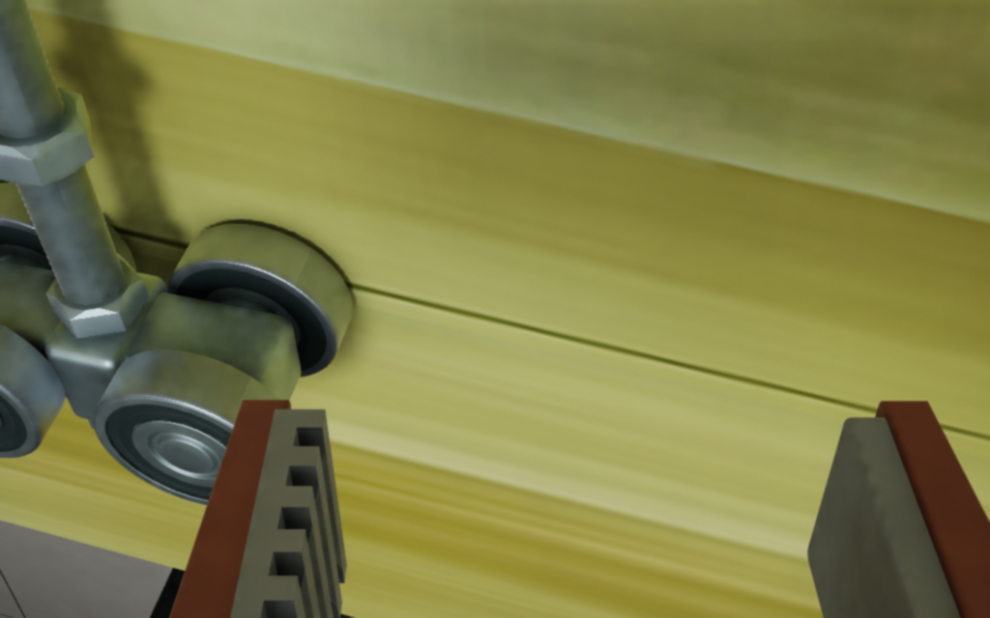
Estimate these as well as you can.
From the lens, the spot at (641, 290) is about 7.8 in away.
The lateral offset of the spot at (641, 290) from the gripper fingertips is 0.7 in right.
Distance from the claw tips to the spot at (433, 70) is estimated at 3.7 in.
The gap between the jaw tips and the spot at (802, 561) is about 6.9 in.
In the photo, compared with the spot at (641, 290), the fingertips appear lower.
